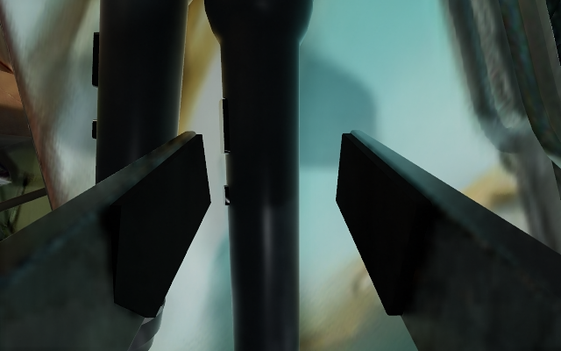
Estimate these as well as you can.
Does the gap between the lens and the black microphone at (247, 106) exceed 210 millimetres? no
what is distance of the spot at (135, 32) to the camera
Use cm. The camera is 9.9 centimetres from the spot at (135, 32).
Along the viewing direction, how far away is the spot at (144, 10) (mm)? Close to 99 millimetres.
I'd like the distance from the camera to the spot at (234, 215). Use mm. Approximately 105 millimetres.
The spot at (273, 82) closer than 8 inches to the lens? yes
